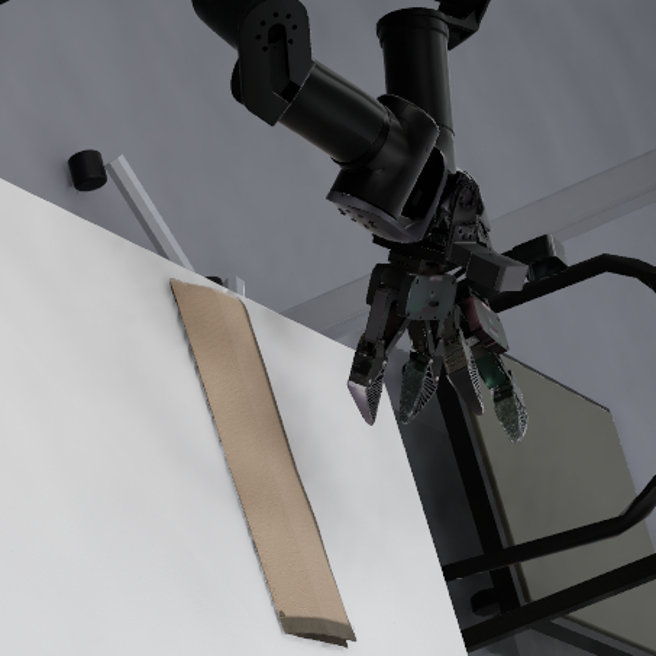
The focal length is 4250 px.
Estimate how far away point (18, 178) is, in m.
6.33
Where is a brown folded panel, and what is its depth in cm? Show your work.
Location: (210, 342)
Edges: (203, 285), (322, 641)
Apparent size = √((322 − 203)² + (641 − 285)²) = 375 px
Real size ≈ 40.3 cm
Depth = focal length × real size / apparent size = 4250 × 40.3 / 375 = 456.7 cm
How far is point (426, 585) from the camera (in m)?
4.80
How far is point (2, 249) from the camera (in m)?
4.14
